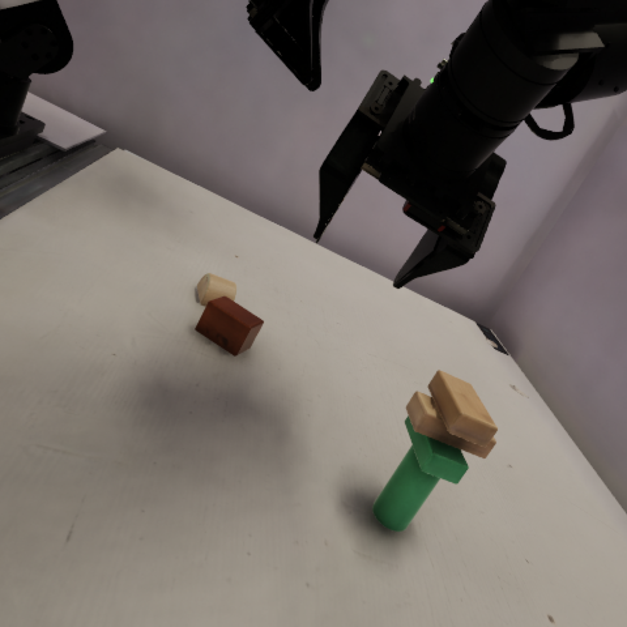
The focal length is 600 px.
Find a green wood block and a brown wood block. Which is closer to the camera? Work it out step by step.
Green wood block: pixel (446, 459), depth ≈ 39.8 cm
Brown wood block: pixel (235, 336), depth ≈ 53.1 cm
Comparison: 39.8 < 53.1
Closer: green wood block
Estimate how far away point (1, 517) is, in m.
0.283
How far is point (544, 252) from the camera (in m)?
1.136
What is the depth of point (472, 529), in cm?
49.4
